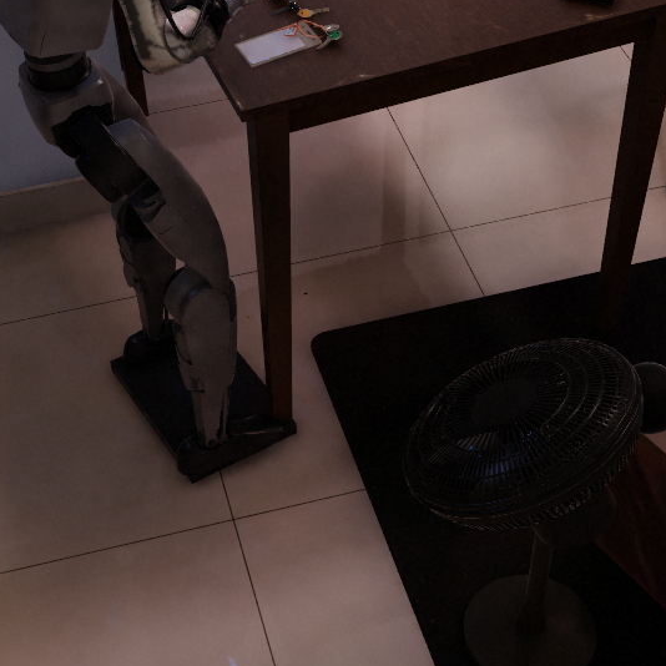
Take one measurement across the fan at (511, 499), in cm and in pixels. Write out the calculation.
Real size ≈ 28.7 cm
Opposite edges: (403, 459), (602, 533)
Size in the image = √((602 - 403)² + (533 - 459)²) = 212 px
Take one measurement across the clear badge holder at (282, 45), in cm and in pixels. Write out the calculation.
Real size ≈ 15.2 cm
Opposite edges: (240, 52), (339, 28)
Size in the image = √((339 - 240)² + (52 - 28)²) = 102 px
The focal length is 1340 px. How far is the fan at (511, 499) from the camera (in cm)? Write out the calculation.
Depth = focal length · real size / size in the image = 1340 · 28.7 / 212 = 181.4 cm
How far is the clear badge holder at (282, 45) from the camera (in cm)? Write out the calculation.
Depth = focal length · real size / size in the image = 1340 · 15.2 / 102 = 199.7 cm
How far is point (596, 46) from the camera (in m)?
2.065
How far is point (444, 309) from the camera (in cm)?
265.2
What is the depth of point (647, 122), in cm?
222.0
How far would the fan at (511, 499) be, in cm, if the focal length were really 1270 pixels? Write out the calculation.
Depth = focal length · real size / size in the image = 1270 · 28.7 / 212 = 171.9 cm
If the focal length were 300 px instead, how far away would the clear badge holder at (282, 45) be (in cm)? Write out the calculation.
Depth = focal length · real size / size in the image = 300 · 15.2 / 102 = 44.7 cm
